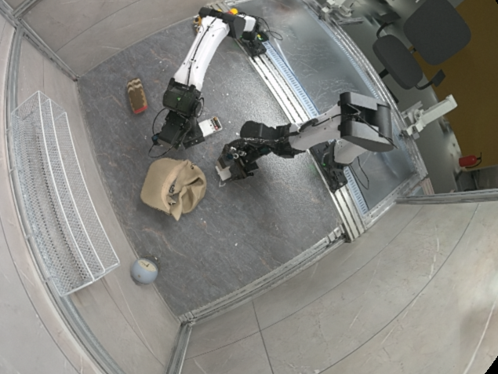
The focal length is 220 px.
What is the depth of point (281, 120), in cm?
76.6
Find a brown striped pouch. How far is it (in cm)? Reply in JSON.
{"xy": [136, 88], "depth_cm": 71.0}
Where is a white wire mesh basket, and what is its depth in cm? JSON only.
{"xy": [93, 279], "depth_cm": 28.5}
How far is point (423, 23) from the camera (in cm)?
93.2
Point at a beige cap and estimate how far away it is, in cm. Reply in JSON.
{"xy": [172, 185], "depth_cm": 70.7}
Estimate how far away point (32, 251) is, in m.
0.269
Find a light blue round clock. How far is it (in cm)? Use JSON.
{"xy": [148, 270], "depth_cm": 59.5}
